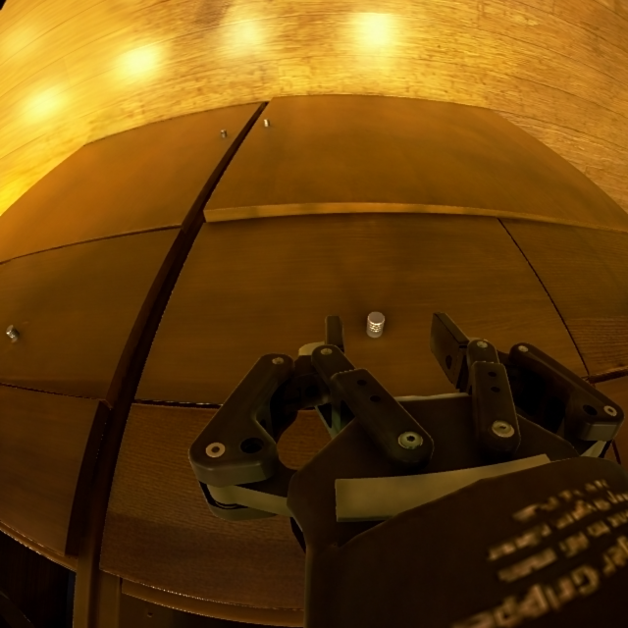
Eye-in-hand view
Is the tool tip closer to the surface at (x=308, y=141) or the surface at (x=444, y=259)?
(A) the surface at (x=308, y=141)
(B) the surface at (x=444, y=259)
Answer: B
Q: how far are the fingertips from the surface at (x=93, y=264)?
(A) 341 mm
(B) 159 mm
Answer: A
